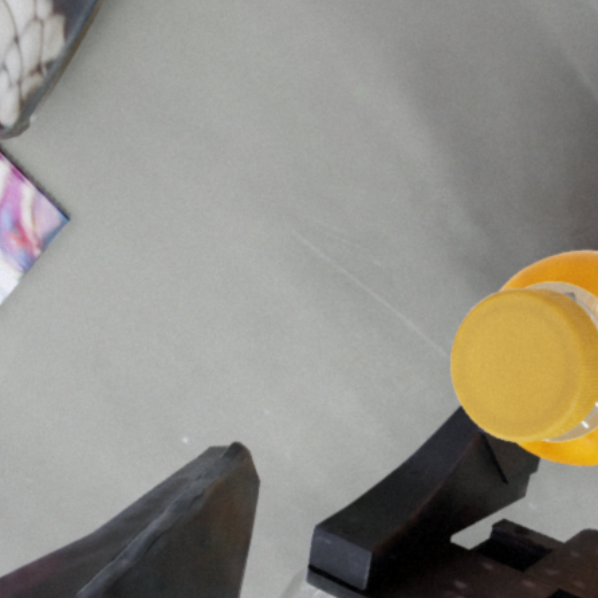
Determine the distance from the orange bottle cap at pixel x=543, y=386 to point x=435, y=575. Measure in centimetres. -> 8.4
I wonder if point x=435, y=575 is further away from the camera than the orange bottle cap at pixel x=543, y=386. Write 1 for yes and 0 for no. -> 1
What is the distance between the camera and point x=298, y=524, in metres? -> 0.535
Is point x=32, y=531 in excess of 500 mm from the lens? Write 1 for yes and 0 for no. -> 1
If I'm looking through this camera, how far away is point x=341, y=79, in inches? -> 14.3
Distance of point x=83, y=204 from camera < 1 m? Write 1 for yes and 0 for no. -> 1
